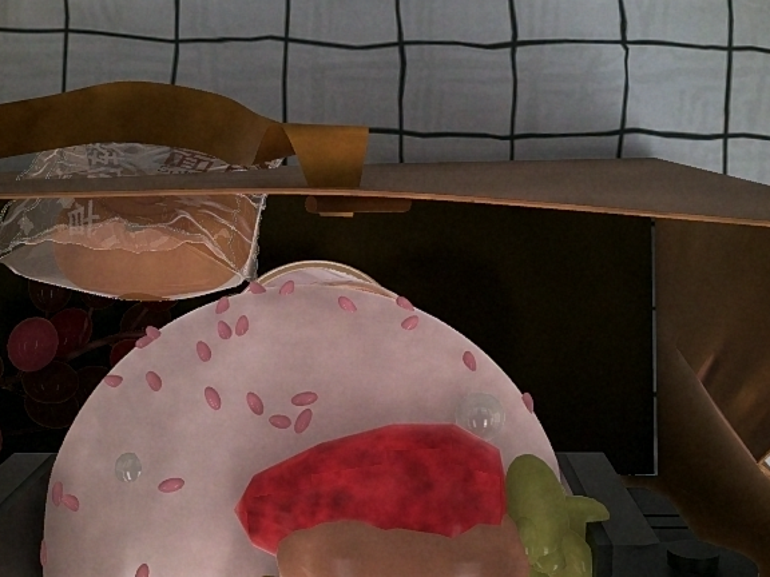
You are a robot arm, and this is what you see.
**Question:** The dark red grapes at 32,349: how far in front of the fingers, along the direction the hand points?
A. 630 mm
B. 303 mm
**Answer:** B. 303 mm

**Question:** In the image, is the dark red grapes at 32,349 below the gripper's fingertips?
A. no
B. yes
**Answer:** A. no

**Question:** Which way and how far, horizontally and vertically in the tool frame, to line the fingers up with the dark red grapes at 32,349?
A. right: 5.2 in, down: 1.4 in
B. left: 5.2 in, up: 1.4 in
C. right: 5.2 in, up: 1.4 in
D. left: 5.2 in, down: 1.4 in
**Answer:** D. left: 5.2 in, down: 1.4 in

